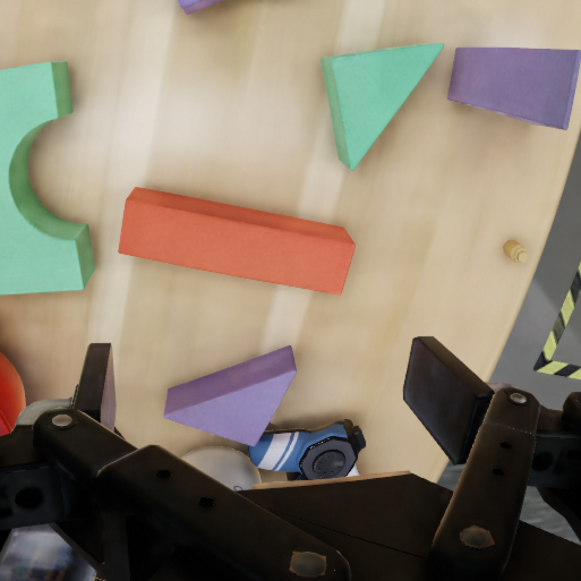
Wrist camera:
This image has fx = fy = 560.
1. How far away from the viewer does the large green arch block at column 13, row 109 sit? [inches]
Estimated at 11.7 inches.
2. How far is the long red block at column 198, row 224 from where the picture was taken? [inches]
Depth: 13.4 inches.
3. how far away is the surface at column 61, row 579 from the camera in this shot
[inches]
Approximately 12.4 inches.
4. The surface at column 153, row 285 is how far from the camera? [inches]
Depth: 15.5 inches.
5. What is the depth value of the purple triangle block at column 229, row 392? [inches]
Maybe 15.5 inches.
6. Where along the depth axis is the surface at column 190, row 208, counting from the camera? [inches]
13.5 inches, roughly.
